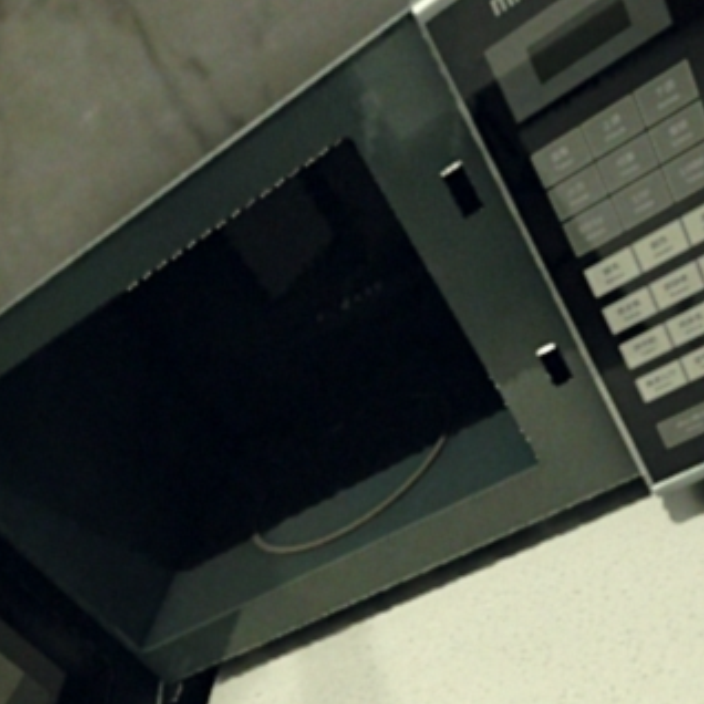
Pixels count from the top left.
Input: What's the z-distance of point <107, 173> from the camera?
Output: About 70.3 centimetres.
Input: Compared with point <280, 160>, is point <567, 56> farther from the camera?
Output: No.
Input: Checking: how far is point <169, 193> from my camera right now?
Output: About 35.4 centimetres.
Input: What's the depth of point <96, 153> in this frame?
Output: About 69.8 centimetres.
Input: Range to point <375, 576>?
Output: About 43.2 centimetres.
Input: Give the depth of point <364, 687> relative to the camera.
Output: About 39.9 centimetres.
